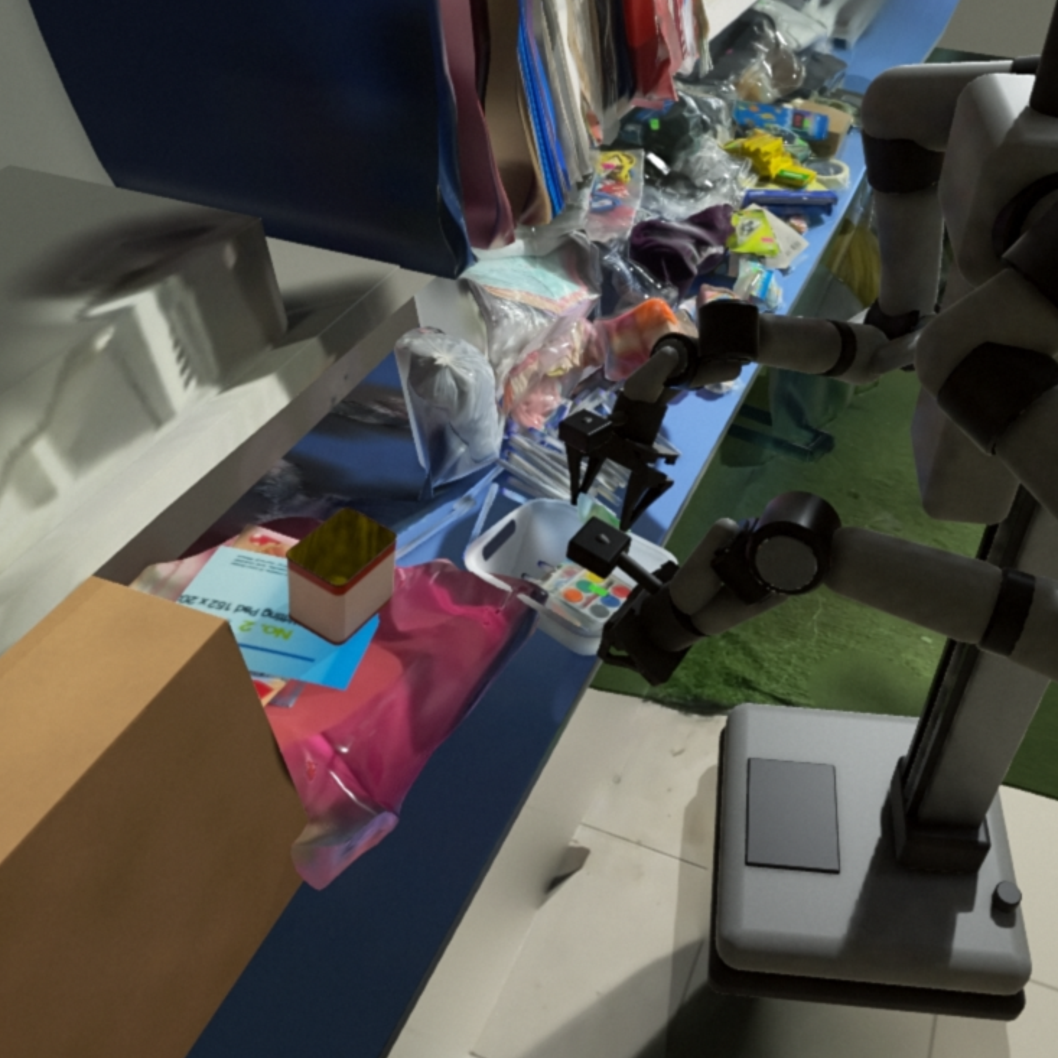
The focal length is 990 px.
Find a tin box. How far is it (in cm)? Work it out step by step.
Location: (348, 546)
Endpoints: (291, 619), (389, 529)
Apparent span = sqrt((389 - 291)^2 + (619 - 529)^2) = 133 px
Physical span ≈ 14.1 cm
Distance = focal length * physical span / apparent span = 990 * 14.1 / 133 = 105.0 cm
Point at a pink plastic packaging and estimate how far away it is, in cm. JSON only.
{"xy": [393, 732], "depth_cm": 102.3}
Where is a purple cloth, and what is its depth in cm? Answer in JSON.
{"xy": [677, 241], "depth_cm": 163.7}
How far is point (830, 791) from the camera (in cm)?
164.8
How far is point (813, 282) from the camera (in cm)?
255.5
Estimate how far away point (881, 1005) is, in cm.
152.1
